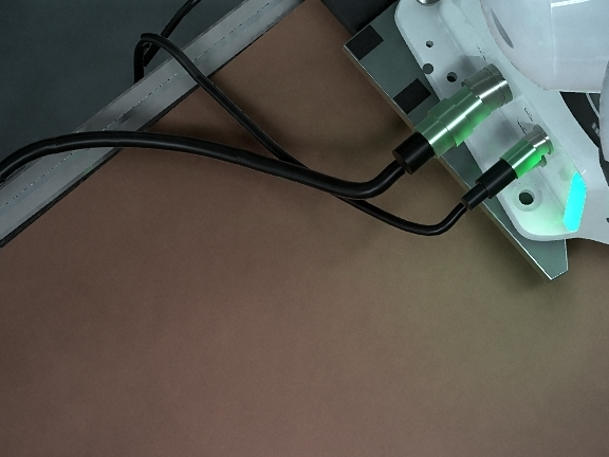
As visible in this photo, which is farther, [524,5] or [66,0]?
[66,0]

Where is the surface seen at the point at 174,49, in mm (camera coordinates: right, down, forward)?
(-72, -100, 1760)

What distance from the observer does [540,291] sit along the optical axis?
1755 millimetres

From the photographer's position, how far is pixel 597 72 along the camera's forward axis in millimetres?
1389

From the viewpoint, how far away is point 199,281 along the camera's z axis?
1.747m

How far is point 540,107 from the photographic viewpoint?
1.661 meters

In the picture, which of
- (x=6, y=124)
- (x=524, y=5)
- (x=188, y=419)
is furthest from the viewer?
(x=6, y=124)

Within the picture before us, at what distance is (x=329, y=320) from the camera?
1746 millimetres

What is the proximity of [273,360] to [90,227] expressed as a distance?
4.92 inches

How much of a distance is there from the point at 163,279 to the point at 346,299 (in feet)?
0.333

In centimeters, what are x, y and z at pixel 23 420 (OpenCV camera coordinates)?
(-15.3, 10.5, 172.7)

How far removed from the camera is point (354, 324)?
174.7cm

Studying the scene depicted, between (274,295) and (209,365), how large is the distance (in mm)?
53

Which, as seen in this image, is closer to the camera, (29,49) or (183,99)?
(183,99)

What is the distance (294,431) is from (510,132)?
20.1 cm

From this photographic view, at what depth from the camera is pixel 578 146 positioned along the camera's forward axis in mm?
1648

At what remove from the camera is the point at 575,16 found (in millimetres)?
1369

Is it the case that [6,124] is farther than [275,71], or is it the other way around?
[6,124]

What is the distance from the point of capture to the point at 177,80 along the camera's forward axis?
5.853 ft

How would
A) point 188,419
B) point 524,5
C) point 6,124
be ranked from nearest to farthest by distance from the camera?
1. point 524,5
2. point 188,419
3. point 6,124

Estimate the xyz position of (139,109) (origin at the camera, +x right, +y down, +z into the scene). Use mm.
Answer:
(-93, -67, 1780)

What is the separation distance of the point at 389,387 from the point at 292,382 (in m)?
0.054

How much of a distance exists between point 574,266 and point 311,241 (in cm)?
14.7
